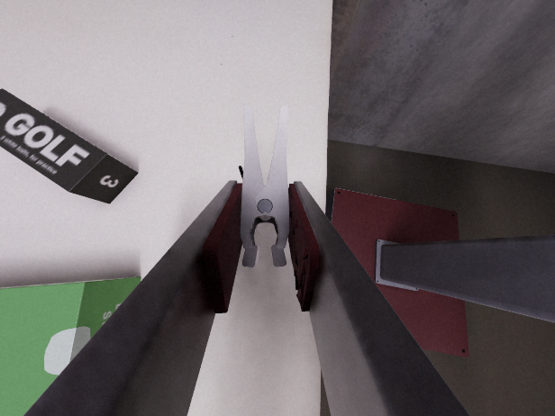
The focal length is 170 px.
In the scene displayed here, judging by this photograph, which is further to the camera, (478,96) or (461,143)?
(461,143)

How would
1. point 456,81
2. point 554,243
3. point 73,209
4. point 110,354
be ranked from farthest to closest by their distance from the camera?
1. point 456,81
2. point 554,243
3. point 73,209
4. point 110,354

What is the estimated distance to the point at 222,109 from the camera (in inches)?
8.22

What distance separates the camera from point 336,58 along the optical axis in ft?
2.42

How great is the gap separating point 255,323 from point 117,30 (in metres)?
0.40

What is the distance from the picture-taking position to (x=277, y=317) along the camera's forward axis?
15.9 centimetres

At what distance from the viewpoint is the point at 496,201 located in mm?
1178

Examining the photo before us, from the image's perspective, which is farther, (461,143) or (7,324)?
(461,143)

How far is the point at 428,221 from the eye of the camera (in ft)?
2.58

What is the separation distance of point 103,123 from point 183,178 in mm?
117

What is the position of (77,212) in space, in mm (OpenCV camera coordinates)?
(-196, 3, 171)

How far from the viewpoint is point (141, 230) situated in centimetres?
17.1

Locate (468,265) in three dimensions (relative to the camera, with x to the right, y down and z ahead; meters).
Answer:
(0.443, 0.131, 0.403)

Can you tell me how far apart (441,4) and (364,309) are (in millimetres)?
1003

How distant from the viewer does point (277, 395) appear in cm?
14.5

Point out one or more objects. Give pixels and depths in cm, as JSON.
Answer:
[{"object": "white clip", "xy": [268, 200], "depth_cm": 6.7}, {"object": "black packet", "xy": [81, 173], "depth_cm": 14.3}]

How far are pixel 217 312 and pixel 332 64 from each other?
1014 millimetres

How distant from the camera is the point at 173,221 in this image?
0.571ft
